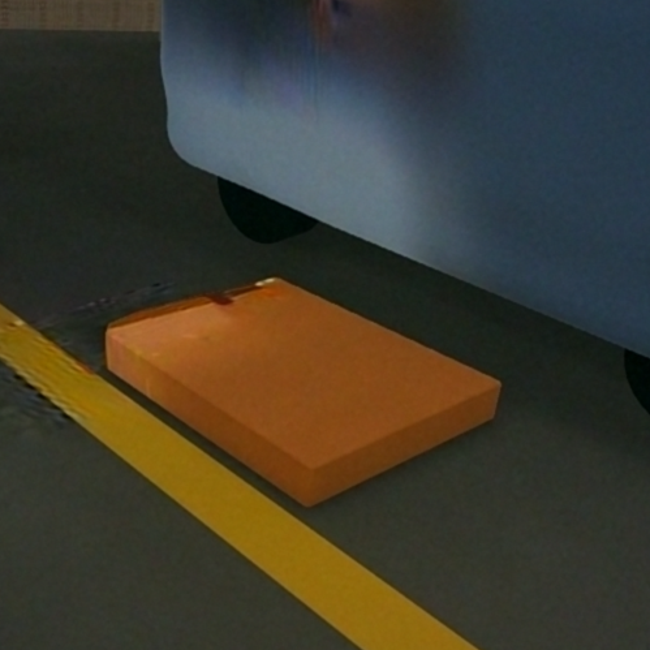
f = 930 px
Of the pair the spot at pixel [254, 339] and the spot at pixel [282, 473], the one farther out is the spot at pixel [254, 339].
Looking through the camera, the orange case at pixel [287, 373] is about 70.7 cm away.
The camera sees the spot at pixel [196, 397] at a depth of 67.2 cm.
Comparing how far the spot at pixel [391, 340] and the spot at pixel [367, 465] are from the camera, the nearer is the spot at pixel [367, 465].
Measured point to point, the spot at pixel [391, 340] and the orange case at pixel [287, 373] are 10.9 cm apart.
